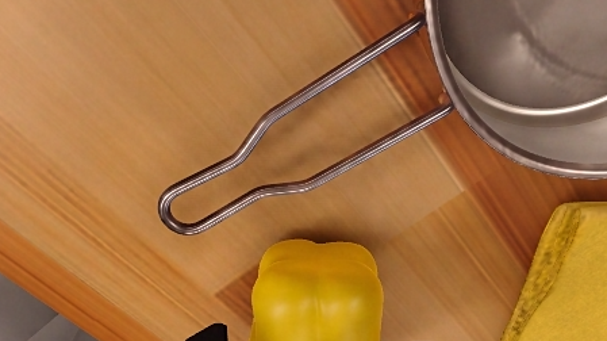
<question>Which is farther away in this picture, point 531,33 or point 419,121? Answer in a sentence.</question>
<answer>The more distant is point 531,33.</answer>
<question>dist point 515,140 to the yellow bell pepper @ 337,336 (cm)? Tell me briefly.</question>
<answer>Approximately 6.8cm.</answer>
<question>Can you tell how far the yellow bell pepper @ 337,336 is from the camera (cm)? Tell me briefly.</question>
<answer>11.4cm, roughly.</answer>
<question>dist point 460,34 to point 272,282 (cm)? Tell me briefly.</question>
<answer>Around 8.3cm, point to point.</answer>
